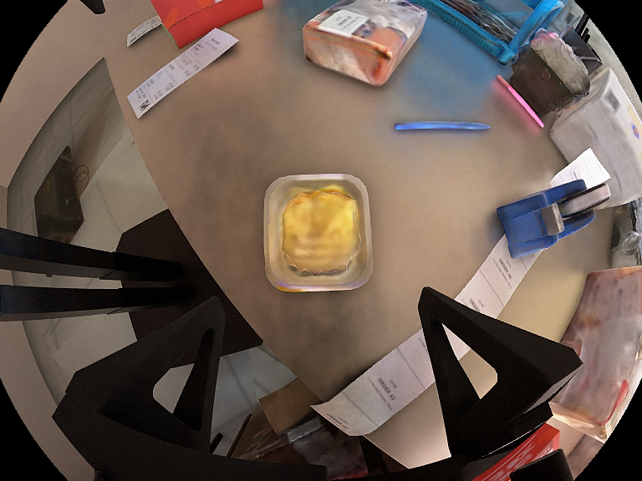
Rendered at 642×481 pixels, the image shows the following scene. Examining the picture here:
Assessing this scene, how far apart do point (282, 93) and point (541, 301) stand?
0.40 m

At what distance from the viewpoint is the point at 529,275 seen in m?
0.21

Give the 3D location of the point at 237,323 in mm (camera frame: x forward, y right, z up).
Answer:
(762, -287, -287)

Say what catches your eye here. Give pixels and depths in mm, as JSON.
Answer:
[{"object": "white order receipt", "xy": [209, 44], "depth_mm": 247}, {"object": "blue tape dispenser", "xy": [540, 211], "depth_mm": 163}, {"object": "dark brown container", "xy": [532, 68], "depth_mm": 199}, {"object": "yellow food", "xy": [326, 230], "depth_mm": 177}, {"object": "small package", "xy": [380, 46], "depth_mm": 185}]

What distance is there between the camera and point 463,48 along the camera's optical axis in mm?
267

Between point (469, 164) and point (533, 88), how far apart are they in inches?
9.54

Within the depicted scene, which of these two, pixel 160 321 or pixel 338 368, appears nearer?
pixel 338 368

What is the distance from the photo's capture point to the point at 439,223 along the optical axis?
0.21m

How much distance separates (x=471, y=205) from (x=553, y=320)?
0.21 metres

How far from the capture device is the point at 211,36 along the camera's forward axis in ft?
0.81

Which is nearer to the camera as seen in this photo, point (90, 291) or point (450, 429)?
point (450, 429)

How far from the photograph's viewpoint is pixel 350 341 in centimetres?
19.5

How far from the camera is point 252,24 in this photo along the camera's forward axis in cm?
26.3

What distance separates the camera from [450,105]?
240 mm

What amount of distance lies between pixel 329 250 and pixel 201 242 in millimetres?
122

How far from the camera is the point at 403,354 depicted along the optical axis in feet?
0.63

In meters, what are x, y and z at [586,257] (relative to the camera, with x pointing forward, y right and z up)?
(0.212, 0.422, -0.027)

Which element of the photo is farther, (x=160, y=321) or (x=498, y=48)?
(x=160, y=321)
